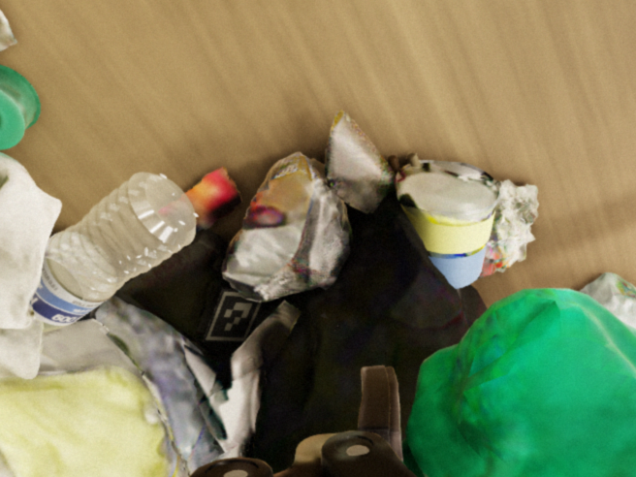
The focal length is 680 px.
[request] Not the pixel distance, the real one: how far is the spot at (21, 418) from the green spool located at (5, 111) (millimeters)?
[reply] approx. 267 mm
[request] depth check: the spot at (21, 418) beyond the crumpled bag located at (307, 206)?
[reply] yes
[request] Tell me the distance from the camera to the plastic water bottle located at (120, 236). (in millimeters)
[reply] approx. 477 mm
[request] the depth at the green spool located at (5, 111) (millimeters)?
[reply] approx. 464 mm
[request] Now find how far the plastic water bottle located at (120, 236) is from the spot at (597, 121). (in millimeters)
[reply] approx. 338 mm
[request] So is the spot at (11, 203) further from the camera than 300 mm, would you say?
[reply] yes
